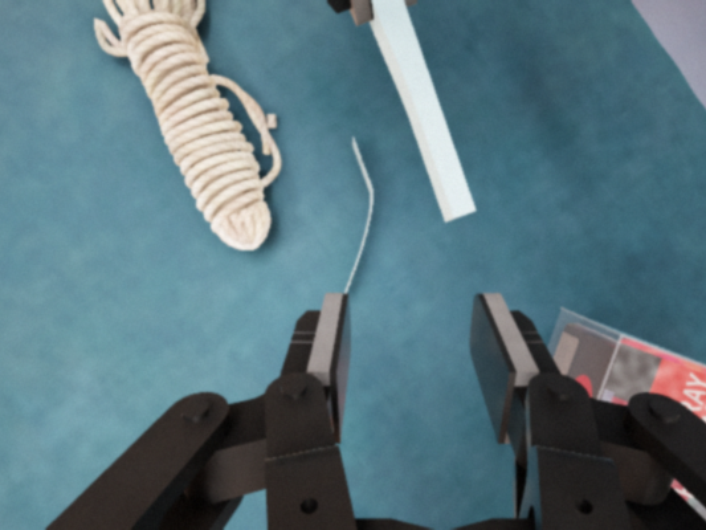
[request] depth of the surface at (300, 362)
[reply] 11.3 cm
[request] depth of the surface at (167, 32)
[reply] 25.2 cm
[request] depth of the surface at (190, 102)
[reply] 25.2 cm
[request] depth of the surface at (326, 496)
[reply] 6.9 cm
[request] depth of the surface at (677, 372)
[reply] 20.2 cm
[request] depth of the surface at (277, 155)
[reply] 28.0 cm
